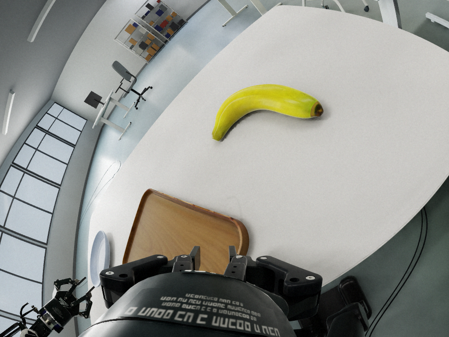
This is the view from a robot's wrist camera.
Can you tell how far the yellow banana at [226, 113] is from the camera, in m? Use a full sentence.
In camera coordinates, the yellow banana has a depth of 0.315 m.
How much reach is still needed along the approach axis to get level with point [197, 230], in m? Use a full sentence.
Along where the gripper points, the separation between its tips and point [197, 230] is 0.100 m.
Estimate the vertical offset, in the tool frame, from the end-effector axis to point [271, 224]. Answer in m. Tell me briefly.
It's 0.026 m up in the gripper's frame.
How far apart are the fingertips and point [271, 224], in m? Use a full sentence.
Distance from the claw tips to point [271, 224] is estimated at 0.077 m.
